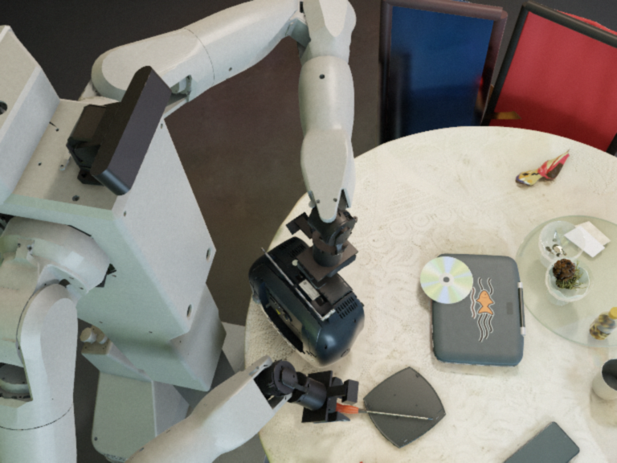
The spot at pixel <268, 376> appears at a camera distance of 1.22m.
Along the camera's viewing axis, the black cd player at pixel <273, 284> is 1.35m out.
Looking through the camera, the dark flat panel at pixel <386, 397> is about 1.41m away.
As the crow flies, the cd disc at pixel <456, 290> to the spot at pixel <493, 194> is 0.31m.
